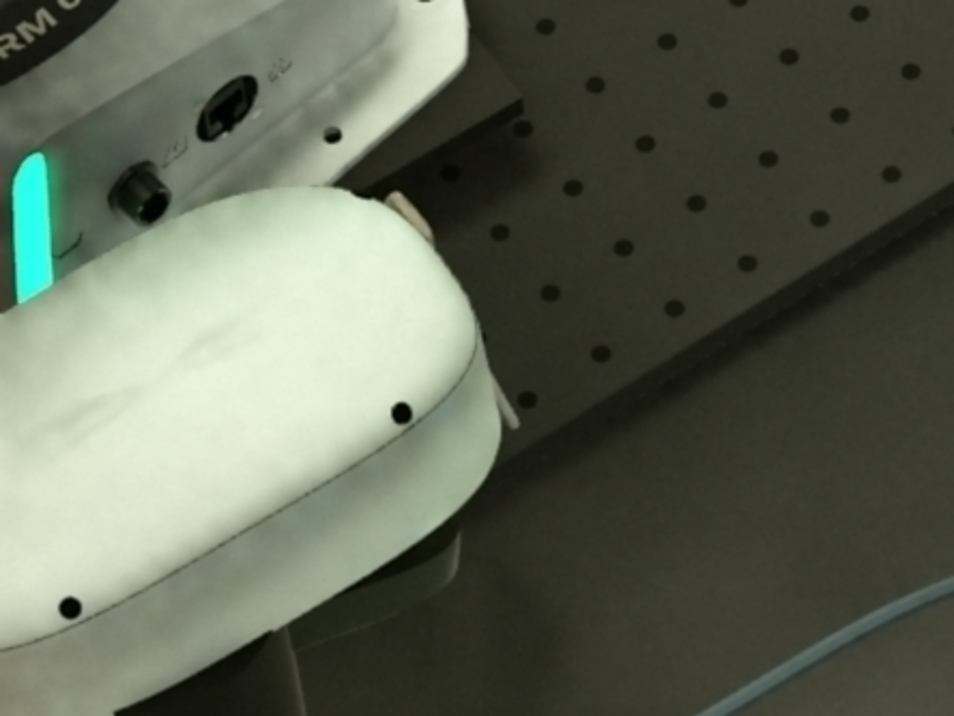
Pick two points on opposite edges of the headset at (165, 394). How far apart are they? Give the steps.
True size ≈ 10.6 cm
Edge pixels: (101, 255), (274, 629)
Size in pixels = √((274 − 101)² + (629 − 255)²) = 412 px
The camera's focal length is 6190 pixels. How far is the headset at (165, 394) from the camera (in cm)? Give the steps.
Depth = focal length × true size ÷ size in pixels = 6190 × 10.6 ÷ 412 = 159.3 cm
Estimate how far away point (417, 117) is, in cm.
180.1
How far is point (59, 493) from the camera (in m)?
1.552
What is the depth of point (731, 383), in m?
1.819
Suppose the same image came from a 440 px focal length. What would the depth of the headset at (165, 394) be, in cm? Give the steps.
Depth = focal length × true size ÷ size in pixels = 440 × 10.6 ÷ 412 = 11.3 cm
